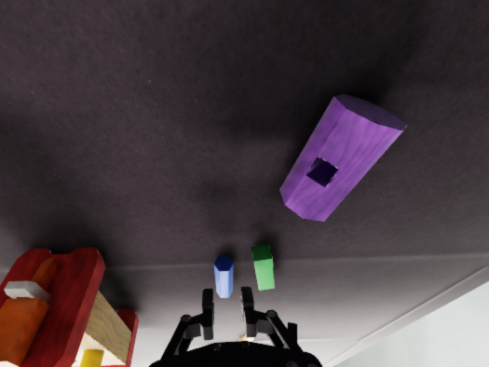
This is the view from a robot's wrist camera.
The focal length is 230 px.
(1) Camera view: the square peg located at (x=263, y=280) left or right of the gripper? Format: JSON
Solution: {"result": "right"}
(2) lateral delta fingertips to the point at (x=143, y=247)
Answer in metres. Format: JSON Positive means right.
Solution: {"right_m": -0.067}
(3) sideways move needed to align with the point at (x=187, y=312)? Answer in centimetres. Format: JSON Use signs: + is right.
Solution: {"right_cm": -4.4}
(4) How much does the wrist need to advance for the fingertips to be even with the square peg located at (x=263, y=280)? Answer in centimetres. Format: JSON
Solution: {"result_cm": 2.3}
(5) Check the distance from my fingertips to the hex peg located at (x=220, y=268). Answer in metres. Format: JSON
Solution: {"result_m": 0.024}
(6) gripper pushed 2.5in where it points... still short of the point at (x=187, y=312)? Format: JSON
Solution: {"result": true}
